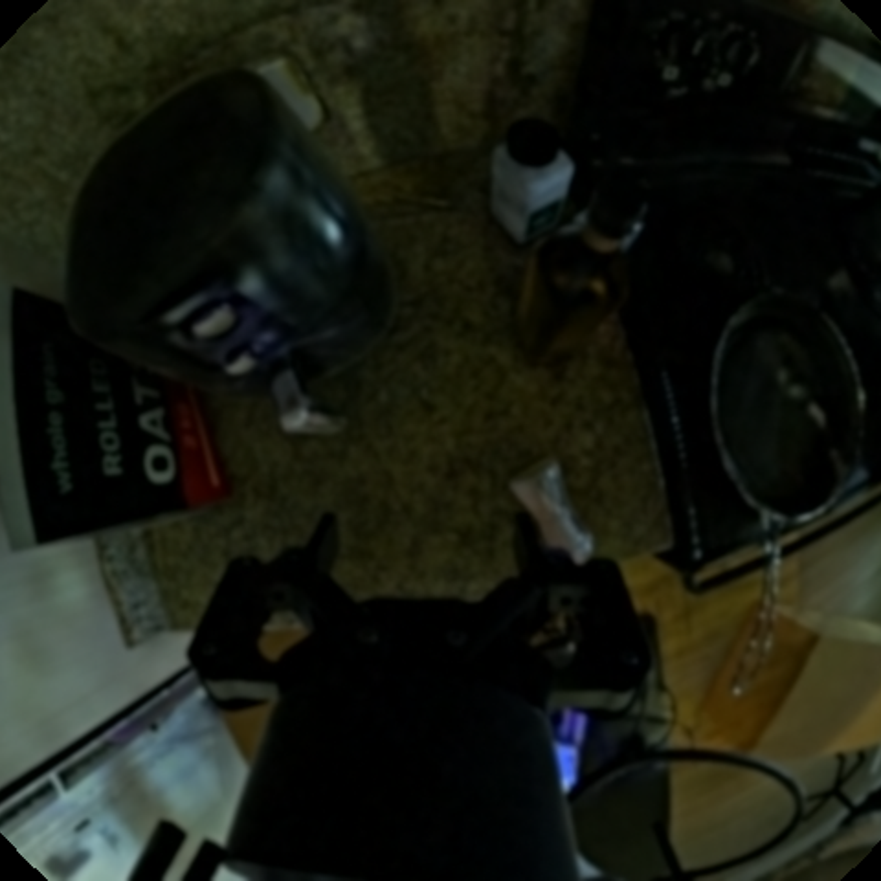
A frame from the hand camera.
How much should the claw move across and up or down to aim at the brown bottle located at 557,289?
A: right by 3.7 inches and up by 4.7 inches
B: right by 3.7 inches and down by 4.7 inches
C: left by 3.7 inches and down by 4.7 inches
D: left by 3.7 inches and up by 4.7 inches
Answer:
A: right by 3.7 inches and up by 4.7 inches
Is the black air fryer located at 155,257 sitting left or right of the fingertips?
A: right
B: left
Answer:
B: left
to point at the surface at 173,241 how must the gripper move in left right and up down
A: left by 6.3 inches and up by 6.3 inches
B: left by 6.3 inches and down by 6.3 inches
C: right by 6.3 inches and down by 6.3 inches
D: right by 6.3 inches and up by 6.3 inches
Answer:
A: left by 6.3 inches and up by 6.3 inches
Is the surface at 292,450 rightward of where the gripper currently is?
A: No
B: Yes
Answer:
A: No
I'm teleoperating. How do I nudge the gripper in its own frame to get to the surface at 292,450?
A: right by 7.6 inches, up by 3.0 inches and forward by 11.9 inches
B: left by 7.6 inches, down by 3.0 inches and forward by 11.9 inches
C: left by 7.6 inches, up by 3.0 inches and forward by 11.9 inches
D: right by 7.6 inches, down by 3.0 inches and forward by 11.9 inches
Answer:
B: left by 7.6 inches, down by 3.0 inches and forward by 11.9 inches
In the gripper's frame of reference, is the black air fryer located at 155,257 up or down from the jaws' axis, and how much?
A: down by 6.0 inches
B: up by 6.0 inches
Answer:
B: up by 6.0 inches
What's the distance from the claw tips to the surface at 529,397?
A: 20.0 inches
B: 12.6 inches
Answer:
B: 12.6 inches
